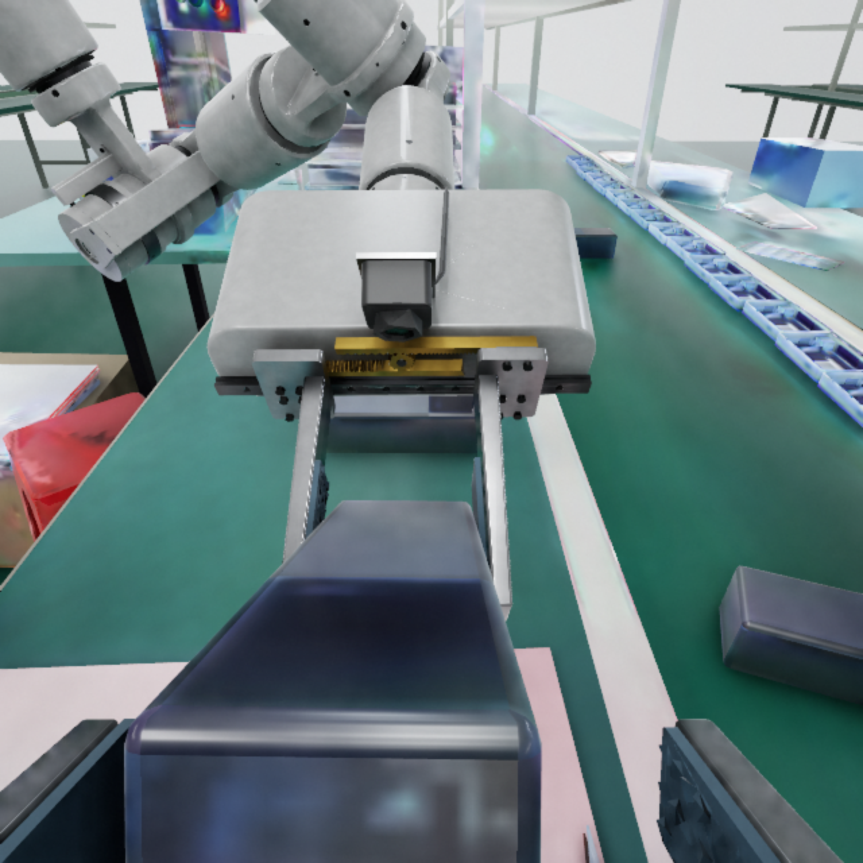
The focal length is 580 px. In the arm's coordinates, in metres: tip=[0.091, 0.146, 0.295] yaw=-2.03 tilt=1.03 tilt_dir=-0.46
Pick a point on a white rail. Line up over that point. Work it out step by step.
White rail: pixel (634, 718)
Where the gripper would land: below the picture
Offset right in the picture ≈ 0.125 m
Offset up in the picture ≈ 0.143 m
Picture right, in the arm's axes = (cos(yaw), sin(yaw)) = (cos(-2.03), sin(-2.03)) = (-0.443, -0.896)
Picture up, in the arm's axes = (-sin(yaw), cos(yaw)) = (0.896, -0.443)
Move = offset right · picture right + offset up · picture up = 0.125 · (-0.443, -0.896) + 0.143 · (0.896, -0.443) = (0.073, -0.175) m
Goal = tip + move = (0.091, 0.146) + (0.073, -0.175) = (0.164, -0.029) m
Length of the move = √(0.073² + (-0.175)²) = 0.190 m
Lined up before the move (within 0.02 m)? 0.190 ≥ 0.02, so no
